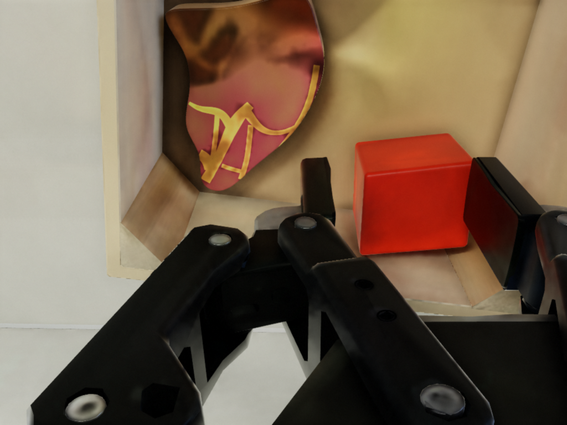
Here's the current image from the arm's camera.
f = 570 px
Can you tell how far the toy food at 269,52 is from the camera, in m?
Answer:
It's 0.186 metres away.
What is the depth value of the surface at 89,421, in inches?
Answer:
Depth: 3.1 inches.
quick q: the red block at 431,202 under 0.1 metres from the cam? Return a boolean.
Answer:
False
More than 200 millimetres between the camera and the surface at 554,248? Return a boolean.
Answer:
False
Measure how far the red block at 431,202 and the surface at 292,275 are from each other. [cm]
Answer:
Looks like 7.5 centimetres.
